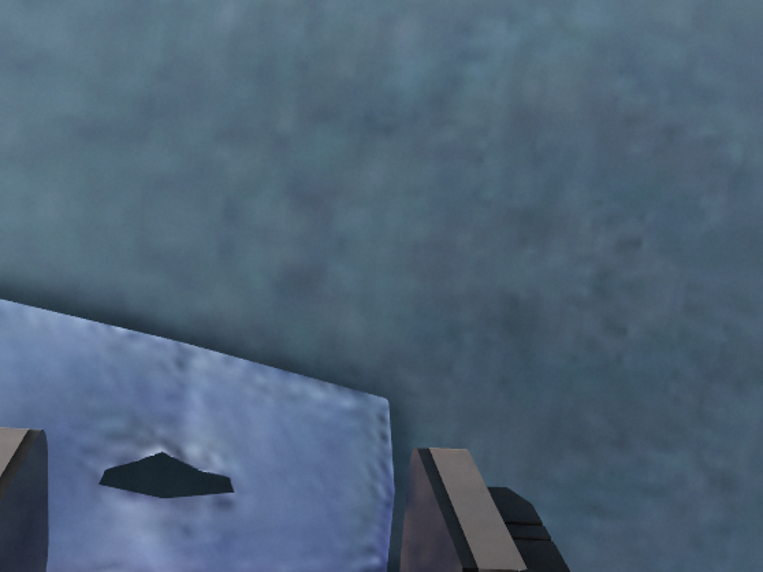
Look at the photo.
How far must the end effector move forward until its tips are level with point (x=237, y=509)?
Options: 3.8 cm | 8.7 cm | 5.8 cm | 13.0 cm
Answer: 3.8 cm
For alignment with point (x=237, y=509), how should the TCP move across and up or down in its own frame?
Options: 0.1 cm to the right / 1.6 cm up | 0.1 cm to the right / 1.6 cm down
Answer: 0.1 cm to the right / 1.6 cm down
